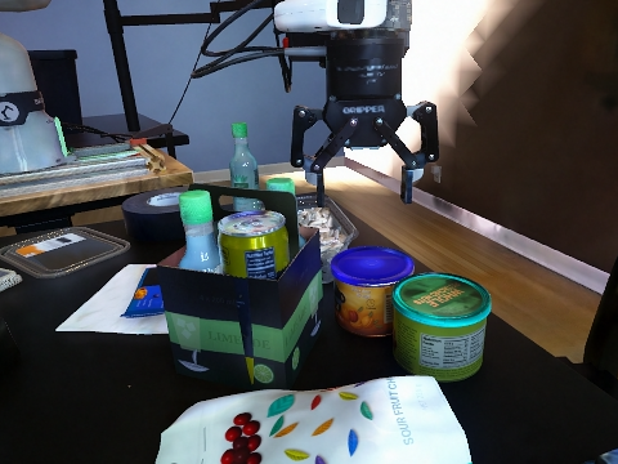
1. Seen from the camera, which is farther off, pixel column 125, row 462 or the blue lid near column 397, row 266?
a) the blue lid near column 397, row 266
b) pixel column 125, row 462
a
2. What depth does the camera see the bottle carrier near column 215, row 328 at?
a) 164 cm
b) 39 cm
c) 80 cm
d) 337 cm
b
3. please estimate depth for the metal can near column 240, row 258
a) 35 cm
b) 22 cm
a
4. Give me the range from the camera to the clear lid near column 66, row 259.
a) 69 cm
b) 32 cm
a
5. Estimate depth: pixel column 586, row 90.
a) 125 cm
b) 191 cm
b
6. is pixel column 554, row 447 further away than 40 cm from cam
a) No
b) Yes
a
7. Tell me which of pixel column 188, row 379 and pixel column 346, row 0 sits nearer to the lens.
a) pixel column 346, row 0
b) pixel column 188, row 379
a
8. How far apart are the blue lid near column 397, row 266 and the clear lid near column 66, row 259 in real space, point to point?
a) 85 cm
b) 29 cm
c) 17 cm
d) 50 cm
d
